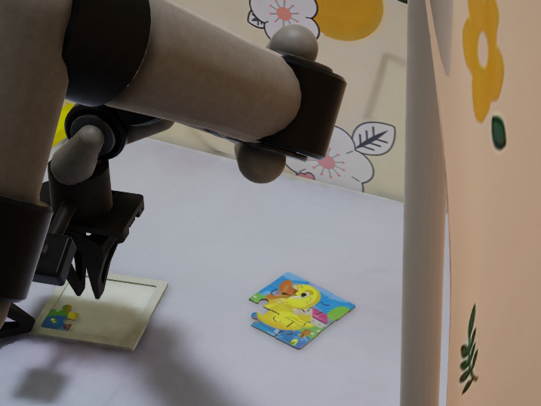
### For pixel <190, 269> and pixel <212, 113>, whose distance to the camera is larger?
Pixel <190, 269> is more distant.

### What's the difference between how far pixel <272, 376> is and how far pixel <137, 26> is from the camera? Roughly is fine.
About 0.5 m.

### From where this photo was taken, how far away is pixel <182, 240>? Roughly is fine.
I'd estimate 1.8 m.

